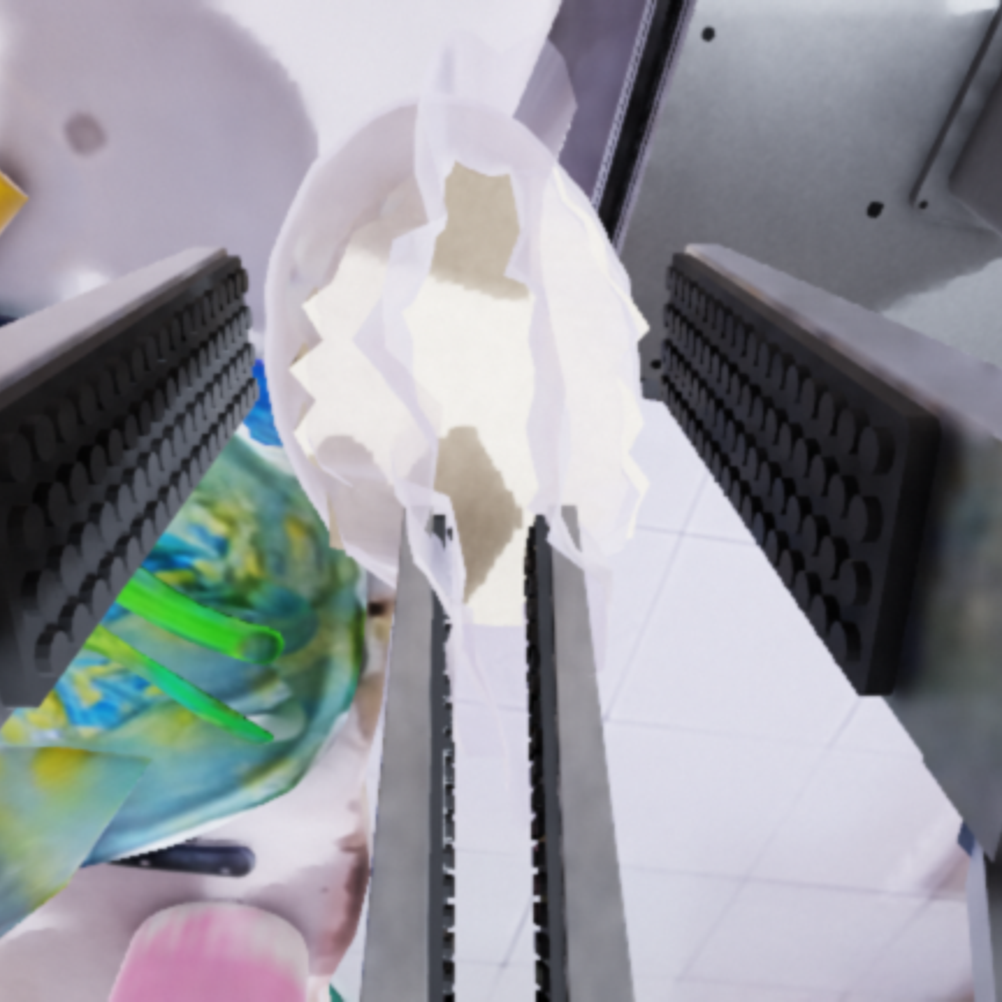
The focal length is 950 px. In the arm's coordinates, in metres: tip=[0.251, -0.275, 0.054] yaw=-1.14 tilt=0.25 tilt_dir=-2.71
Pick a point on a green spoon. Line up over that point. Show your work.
Green spoon: at (200, 699)
Going straight down, the gripper lands at: (458, 235)
Offset right in the picture ≈ -0.130 m
Offset up in the picture ≈ -0.290 m
Picture right, in the arm's axes = (cos(yaw), sin(yaw)) = (cos(-1.14), sin(-1.14)) = (0.418, -0.909)
Picture up, in the arm's axes = (-sin(yaw), cos(yaw)) = (0.909, 0.418)
Move = offset right * picture right + offset up * picture up = -0.130 * (0.418, -0.909) + (-0.290) * (0.909, 0.418) = (-0.318, -0.003) m
New position = tip + move = (0.251, -0.275) + (-0.318, -0.003) = (-0.067, -0.278) m
Distance to move = sqrt((-0.318)^2 + (-0.003)^2) = 0.318 m
Lined up before moving (within 0.02 m)? 0.318 >= 0.02, so no
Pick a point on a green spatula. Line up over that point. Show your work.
Green spatula: at (209, 629)
Going straight down, the gripper lands at: (458, 235)
Offset right in the picture ≈ -0.119 m
Offset up in the picture ≈ -0.249 m
Picture right, in the arm's axes = (cos(yaw), sin(yaw)) = (cos(-1.14), sin(-1.14)) = (0.418, -0.909)
Picture up, in the arm's axes = (-sin(yaw), cos(yaw)) = (0.909, 0.418)
Move = offset right * picture right + offset up * picture up = -0.119 * (0.418, -0.909) + (-0.249) * (0.909, 0.418) = (-0.276, 0.004) m
New position = tip + move = (0.251, -0.275) + (-0.276, 0.004) = (-0.025, -0.271) m
Distance to move = sqrt((-0.276)^2 + 0.004^2) = 0.276 m
Lined up before moving (within 0.02 m)? 0.276 >= 0.02, so no
